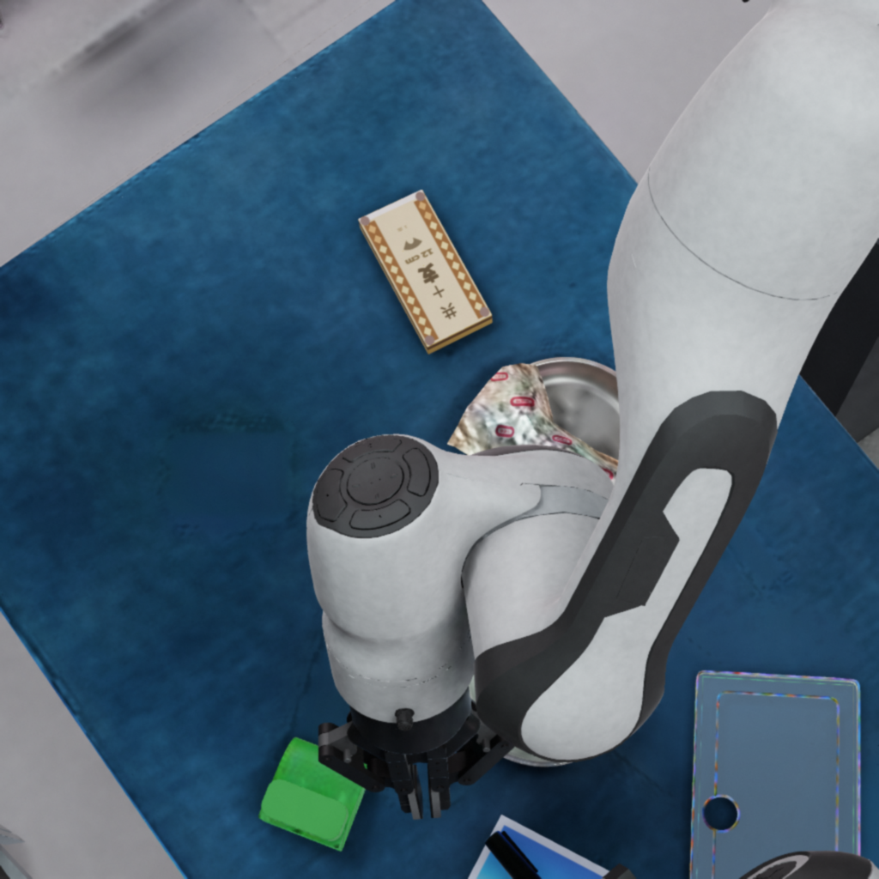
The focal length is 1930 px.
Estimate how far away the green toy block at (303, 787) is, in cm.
137.2
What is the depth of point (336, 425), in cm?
147.9
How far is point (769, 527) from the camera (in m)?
1.44
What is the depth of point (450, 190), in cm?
152.9
